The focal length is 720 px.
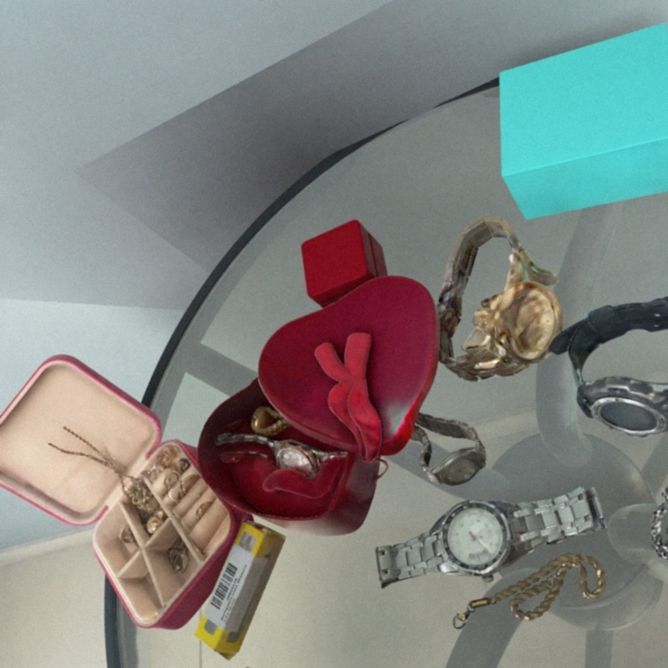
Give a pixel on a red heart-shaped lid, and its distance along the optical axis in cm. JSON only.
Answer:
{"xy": [333, 390], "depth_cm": 47.0}

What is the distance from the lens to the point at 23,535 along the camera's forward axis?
5.264 ft

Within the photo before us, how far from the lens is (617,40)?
47.1 centimetres

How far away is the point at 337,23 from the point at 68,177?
27.8 centimetres

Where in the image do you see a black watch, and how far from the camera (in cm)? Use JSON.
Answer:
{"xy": [617, 397], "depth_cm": 39.9}

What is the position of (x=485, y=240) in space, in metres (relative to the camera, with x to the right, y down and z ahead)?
(0.111, -0.069, 0.530)

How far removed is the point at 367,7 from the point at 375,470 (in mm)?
329

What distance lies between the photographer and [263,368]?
511 mm

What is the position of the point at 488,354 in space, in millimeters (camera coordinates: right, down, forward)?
(99, 13, 464)

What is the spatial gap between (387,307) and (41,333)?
53.4 cm

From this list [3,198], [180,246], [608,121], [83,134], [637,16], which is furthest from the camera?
[180,246]

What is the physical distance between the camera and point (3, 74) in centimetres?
54.0

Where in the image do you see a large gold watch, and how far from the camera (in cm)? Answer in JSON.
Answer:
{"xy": [503, 328], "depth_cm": 44.6}

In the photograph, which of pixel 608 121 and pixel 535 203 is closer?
pixel 608 121

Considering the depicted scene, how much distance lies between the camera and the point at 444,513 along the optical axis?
0.454 metres

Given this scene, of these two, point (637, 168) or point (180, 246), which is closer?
point (637, 168)

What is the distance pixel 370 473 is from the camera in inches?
19.40

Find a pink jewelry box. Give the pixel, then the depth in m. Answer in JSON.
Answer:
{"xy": [73, 430], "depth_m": 0.574}

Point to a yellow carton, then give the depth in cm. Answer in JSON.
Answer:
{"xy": [257, 549], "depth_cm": 50.2}

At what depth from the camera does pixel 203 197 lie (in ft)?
2.226

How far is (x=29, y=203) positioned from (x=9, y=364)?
0.335 meters

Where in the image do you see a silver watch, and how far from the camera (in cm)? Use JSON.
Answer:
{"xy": [477, 531], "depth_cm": 43.6}

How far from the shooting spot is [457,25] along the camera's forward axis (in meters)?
0.537
